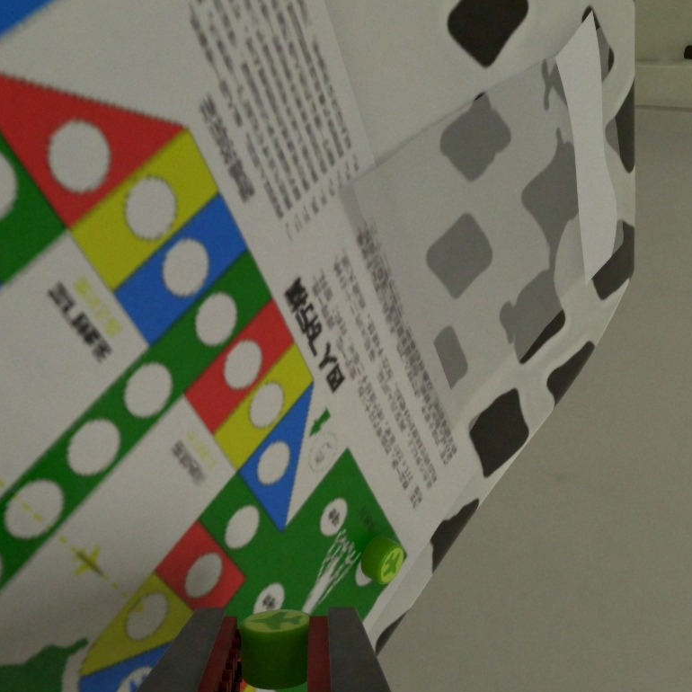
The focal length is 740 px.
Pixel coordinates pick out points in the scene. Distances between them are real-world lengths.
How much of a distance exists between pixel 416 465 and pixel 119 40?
141 millimetres

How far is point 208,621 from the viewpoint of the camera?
4.37 inches

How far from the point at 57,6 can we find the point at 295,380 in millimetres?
87

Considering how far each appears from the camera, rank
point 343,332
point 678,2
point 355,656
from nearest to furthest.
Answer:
point 355,656, point 343,332, point 678,2

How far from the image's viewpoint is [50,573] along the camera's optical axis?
0.125m

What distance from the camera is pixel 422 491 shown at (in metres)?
0.219

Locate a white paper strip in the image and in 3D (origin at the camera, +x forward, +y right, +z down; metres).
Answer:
[582, 75], at (0.215, 0.067, -0.077)

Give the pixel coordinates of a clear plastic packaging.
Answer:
[463, 233]

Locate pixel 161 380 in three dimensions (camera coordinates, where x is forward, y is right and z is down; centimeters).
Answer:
(13.3, -3.4, 0.6)

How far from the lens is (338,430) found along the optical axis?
0.181 meters

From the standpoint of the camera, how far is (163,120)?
0.120 meters

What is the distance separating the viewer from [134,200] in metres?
0.119

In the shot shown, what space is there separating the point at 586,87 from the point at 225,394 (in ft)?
0.478

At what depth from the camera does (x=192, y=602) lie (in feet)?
0.512

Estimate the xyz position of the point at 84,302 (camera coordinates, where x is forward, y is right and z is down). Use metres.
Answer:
(0.117, -0.042, -0.007)

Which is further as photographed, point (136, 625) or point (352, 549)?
point (352, 549)

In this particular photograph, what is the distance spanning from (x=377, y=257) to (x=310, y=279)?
0.023m

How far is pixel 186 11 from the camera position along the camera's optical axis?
0.387ft
